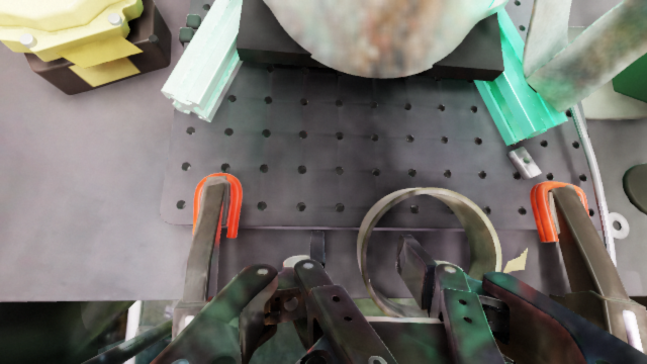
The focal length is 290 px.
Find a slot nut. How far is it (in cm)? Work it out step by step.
Pixel: (517, 156)
Edge pixels: (514, 149), (533, 176)
Size in pixels = sqrt((533 - 514)^2 + (176 - 149)^2) = 33 px
Real size: about 2.2 cm
Distance from the camera = focal length * real size / size in pixels = 290 * 2.2 / 33 = 19.3 cm
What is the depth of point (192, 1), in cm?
22.0
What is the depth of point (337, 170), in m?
0.200
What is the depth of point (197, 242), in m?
0.153
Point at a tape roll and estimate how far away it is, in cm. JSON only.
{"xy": [482, 257], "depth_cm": 17.9}
